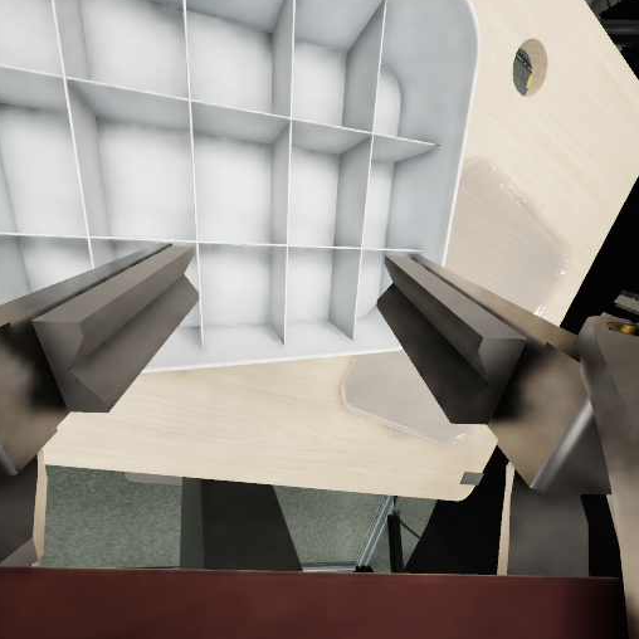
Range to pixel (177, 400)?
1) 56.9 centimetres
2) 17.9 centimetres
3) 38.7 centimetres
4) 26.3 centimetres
4) 26.3 centimetres
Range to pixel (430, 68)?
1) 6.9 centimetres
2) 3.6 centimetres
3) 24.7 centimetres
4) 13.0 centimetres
3) 24.7 centimetres
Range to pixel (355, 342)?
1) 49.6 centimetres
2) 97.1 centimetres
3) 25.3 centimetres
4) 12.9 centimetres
3) 25.3 centimetres
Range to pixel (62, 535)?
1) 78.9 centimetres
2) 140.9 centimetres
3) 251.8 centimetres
1) 78.9 centimetres
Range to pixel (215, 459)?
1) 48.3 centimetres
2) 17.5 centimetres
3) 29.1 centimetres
3) 29.1 centimetres
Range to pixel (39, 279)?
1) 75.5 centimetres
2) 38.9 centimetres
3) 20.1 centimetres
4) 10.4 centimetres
3) 20.1 centimetres
